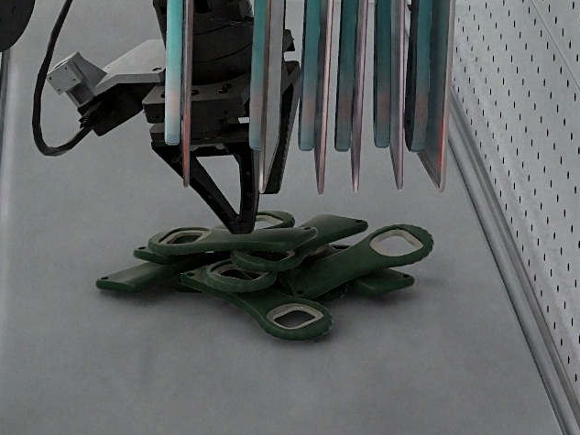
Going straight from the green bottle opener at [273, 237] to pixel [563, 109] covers 20 cm.
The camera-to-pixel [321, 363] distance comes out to 149 cm.
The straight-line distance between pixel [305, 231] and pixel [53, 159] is 28 cm.
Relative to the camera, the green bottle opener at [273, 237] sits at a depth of 156 cm.
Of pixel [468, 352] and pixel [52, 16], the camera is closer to pixel [468, 352].
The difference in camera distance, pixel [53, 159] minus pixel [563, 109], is 26 cm.
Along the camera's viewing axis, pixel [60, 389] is 144 cm out.
